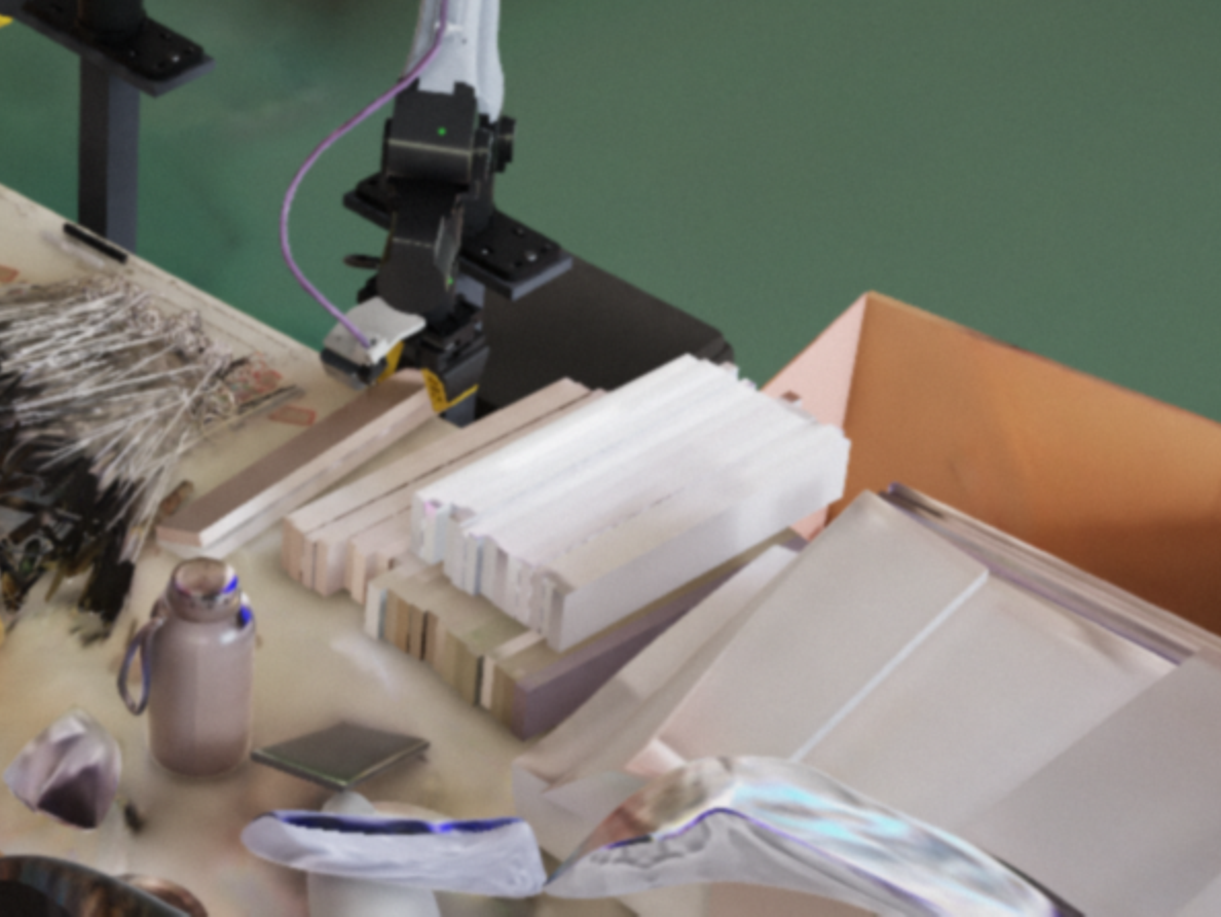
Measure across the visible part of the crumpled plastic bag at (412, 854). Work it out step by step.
Real size ≈ 20.7 cm
Edges: (255, 854), (540, 854)
Apparent size = 540 − 255 = 285 px
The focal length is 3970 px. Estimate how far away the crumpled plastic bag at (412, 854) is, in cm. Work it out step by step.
Depth = focal length × real size / apparent size = 3970 × 20.7 / 285 = 288.3 cm
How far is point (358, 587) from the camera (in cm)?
315.2
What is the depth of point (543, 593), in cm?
303.3
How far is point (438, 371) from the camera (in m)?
3.285
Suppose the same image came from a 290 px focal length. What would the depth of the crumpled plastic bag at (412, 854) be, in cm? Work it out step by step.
Depth = focal length × real size / apparent size = 290 × 20.7 / 285 = 21.1 cm
